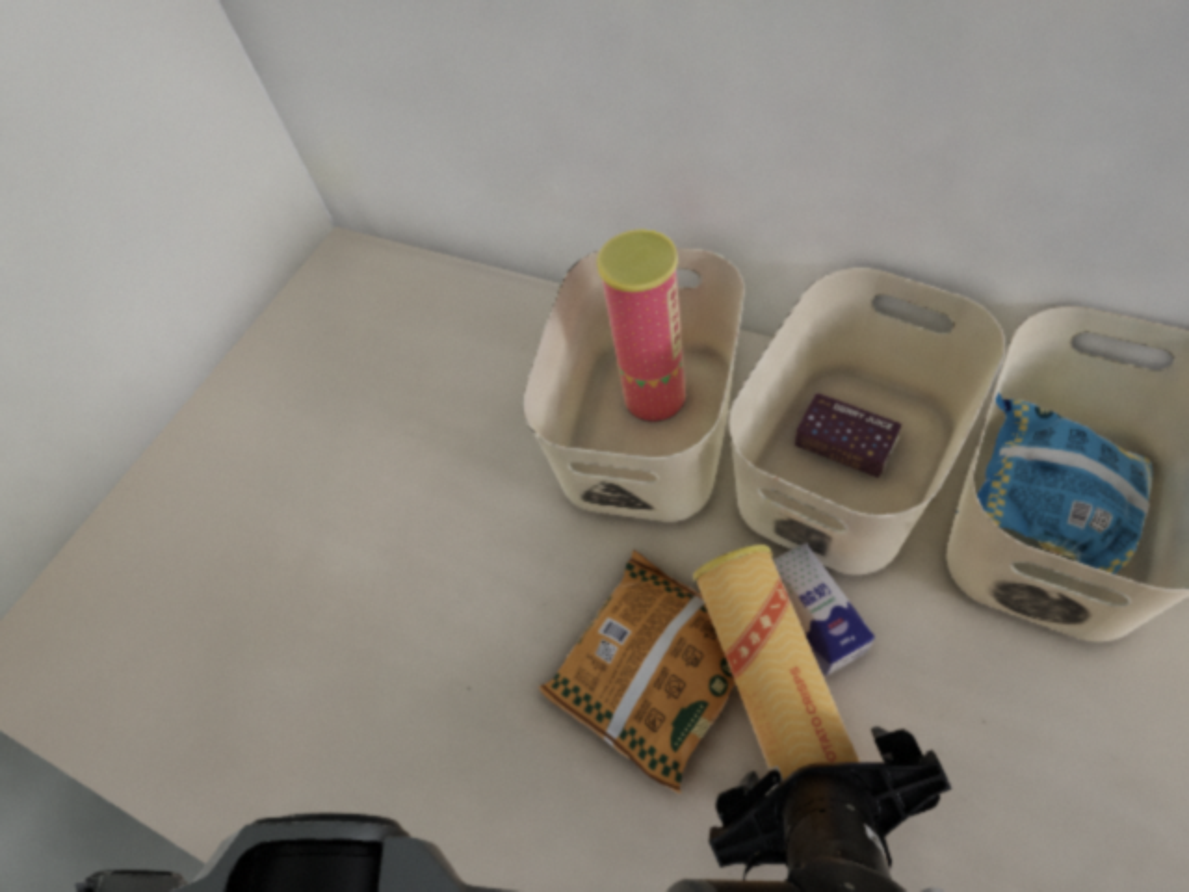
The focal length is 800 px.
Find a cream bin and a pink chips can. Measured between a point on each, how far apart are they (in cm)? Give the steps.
Cream bin: pixel (825, 335), depth ≈ 80.0 cm
Pink chips can: pixel (638, 313), depth ≈ 70.2 cm
Gap in the image plane ≈ 19.4 cm
Depth gap = 80.0 − 70.2 = 9.8 cm
Distance = √(gap in the image plane² + depth gap²) = √(19.4² + 9.8²) = 21.7 cm
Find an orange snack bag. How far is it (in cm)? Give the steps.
Location: (660, 695)
Opposite edges: (589, 625), (717, 715)
Apparent size = √((717 − 589)² + (715 − 625)²) = 156 px
True size ≈ 13.2 cm
Depth = focal length × true size ÷ apparent size = 800 × 13.2 ÷ 156 = 67.7 cm
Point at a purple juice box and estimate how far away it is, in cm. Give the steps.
Location: (851, 426)
Opposite edges: (802, 417), (891, 451)
Apparent size = √((891 − 802)² + (451 − 417)²) = 95 px
True size ≈ 8.8 cm
Depth = focal length × true size ÷ apparent size = 800 × 8.8 ÷ 95 = 74.1 cm
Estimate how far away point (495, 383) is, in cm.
90.9
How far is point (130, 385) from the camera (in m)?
0.89
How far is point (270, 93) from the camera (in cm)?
92.8
